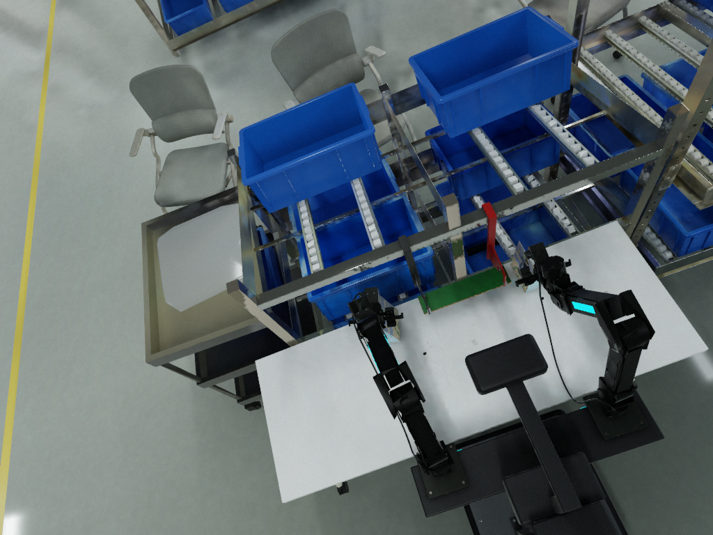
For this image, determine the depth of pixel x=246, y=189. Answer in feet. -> about 6.3 ft
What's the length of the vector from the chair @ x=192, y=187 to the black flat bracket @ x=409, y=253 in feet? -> about 5.7 ft
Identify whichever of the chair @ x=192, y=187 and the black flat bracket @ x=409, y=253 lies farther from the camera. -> the chair
